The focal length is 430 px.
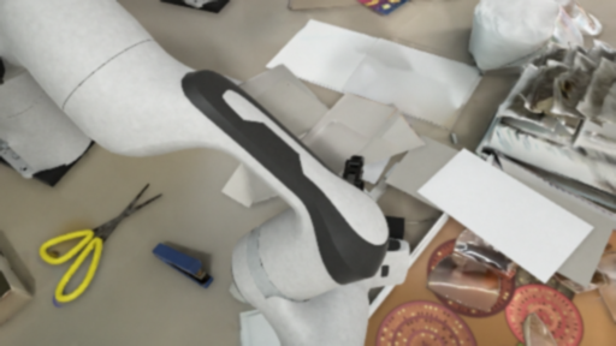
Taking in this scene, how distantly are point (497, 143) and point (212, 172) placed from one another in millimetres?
525

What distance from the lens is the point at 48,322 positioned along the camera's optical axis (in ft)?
2.270

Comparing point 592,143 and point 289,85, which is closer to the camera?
point 592,143

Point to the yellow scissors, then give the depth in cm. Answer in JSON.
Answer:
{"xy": [98, 252], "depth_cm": 74.6}

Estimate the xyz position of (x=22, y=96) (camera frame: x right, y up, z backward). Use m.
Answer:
(-0.505, 0.135, -0.755)

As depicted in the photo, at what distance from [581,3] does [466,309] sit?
0.823 meters

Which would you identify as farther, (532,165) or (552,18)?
(552,18)

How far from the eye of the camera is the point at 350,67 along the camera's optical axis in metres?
0.961

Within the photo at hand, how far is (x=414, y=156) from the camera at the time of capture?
29.94 inches

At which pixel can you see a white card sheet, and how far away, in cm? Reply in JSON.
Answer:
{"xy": [360, 72], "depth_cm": 94.7}

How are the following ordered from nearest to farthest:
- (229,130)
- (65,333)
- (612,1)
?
(229,130) < (65,333) < (612,1)

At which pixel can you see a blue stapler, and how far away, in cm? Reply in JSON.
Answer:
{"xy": [185, 264], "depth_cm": 66.7}

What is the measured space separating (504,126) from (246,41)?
0.654 meters

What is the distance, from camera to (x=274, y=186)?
15.26 inches

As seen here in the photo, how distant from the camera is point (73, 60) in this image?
36.1 centimetres

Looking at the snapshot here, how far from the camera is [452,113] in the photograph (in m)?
0.846

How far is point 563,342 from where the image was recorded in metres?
0.580

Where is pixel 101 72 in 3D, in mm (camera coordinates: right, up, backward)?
(-177, 86, -366)

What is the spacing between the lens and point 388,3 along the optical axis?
1081 millimetres

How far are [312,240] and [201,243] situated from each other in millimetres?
404
